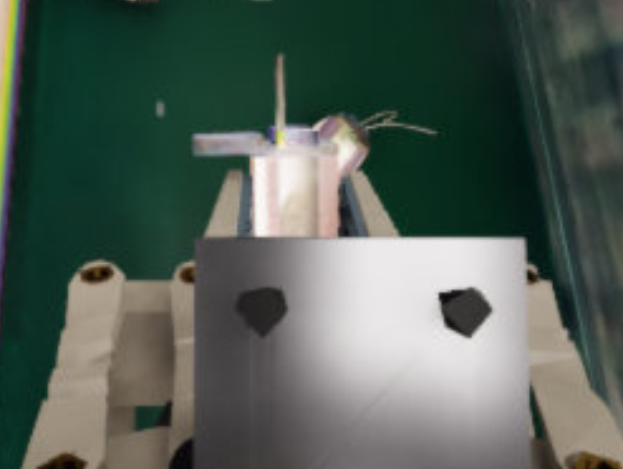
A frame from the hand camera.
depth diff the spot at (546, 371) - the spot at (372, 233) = -4.3 cm
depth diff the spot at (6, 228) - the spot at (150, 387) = 6.9 cm
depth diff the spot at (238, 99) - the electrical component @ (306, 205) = 8.5 cm
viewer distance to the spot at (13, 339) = 19.2 cm
